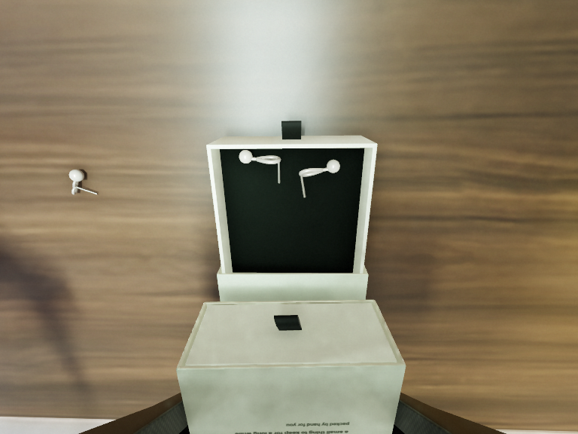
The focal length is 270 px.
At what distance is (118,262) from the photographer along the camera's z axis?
18.0cm

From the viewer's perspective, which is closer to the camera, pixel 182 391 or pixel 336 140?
pixel 182 391

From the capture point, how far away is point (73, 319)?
7.84 inches

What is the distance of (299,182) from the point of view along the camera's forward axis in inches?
5.34

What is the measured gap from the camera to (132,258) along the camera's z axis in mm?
178

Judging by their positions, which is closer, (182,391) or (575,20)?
(182,391)

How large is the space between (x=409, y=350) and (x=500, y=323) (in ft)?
0.215

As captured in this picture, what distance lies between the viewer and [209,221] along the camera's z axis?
16.7 centimetres

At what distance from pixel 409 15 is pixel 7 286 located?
29.2cm

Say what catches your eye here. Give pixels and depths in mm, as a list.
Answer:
- pearl earring (333,167): 125 mm

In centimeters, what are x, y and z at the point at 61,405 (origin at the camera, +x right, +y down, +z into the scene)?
(-19.7, 16.3, 23.7)

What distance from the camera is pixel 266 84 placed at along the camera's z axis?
0.137 m

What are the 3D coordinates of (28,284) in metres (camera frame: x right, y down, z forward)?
(-0.179, 0.046, 0.188)

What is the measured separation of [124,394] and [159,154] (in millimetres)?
210

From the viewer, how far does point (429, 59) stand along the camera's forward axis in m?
0.132

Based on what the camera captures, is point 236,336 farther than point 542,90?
No

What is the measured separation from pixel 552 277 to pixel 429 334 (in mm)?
85

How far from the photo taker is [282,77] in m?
0.136
